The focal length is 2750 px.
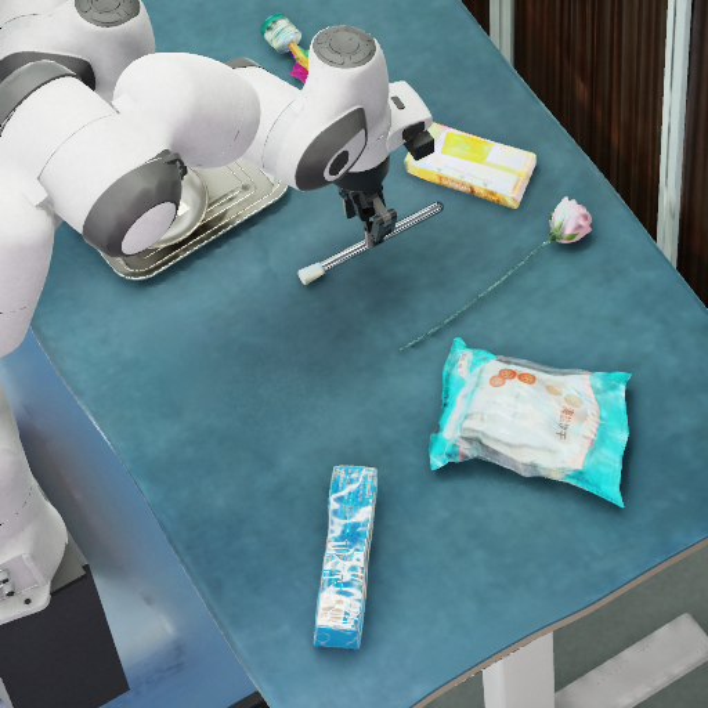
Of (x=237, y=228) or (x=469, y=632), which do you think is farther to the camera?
(x=237, y=228)

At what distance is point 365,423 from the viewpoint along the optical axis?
10.407ft

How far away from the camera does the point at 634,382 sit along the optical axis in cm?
317.6

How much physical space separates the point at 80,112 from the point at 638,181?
110.4cm

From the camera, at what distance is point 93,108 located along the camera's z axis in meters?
2.637

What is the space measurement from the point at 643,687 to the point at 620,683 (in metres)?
0.032

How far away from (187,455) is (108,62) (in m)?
0.463

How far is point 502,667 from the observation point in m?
3.423

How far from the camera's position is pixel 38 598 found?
10.070 ft

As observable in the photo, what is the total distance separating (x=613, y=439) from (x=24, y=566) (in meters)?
0.675

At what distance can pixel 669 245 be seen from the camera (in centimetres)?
346.9

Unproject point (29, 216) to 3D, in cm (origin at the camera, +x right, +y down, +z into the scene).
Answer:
(-30.9, -13.1, 262.0)

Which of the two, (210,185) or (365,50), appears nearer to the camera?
(365,50)

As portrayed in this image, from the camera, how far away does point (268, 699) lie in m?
2.995

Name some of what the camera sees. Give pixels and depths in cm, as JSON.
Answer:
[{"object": "pink rose", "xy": [570, 221], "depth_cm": 325.2}, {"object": "blue box", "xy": [353, 480], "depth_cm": 307.5}, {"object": "stick", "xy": [410, 219], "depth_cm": 330.2}, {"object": "colourful feather shuttlecock", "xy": [288, 42], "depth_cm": 345.0}, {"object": "yellow packet", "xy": [452, 169], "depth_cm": 333.0}]

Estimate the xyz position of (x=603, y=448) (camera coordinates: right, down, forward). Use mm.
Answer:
(281, 107, 3095)

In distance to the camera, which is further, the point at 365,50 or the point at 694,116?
the point at 694,116

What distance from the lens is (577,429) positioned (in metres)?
3.103
